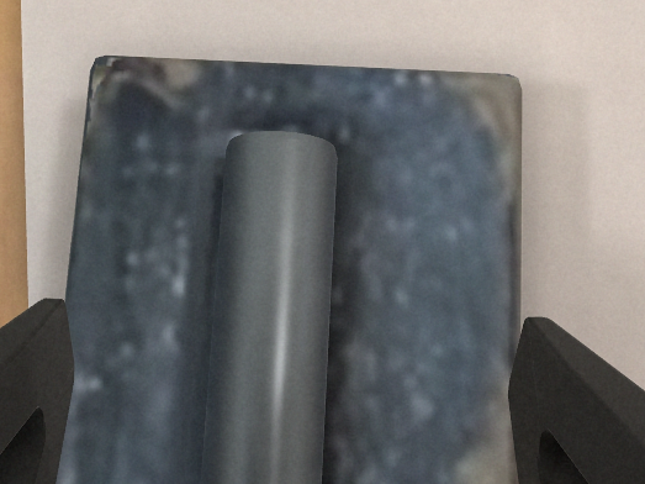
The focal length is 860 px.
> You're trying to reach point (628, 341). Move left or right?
right
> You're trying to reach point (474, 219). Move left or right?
right
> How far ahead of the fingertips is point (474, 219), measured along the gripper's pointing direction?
7 centimeters
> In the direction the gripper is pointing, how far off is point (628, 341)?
8 centimeters
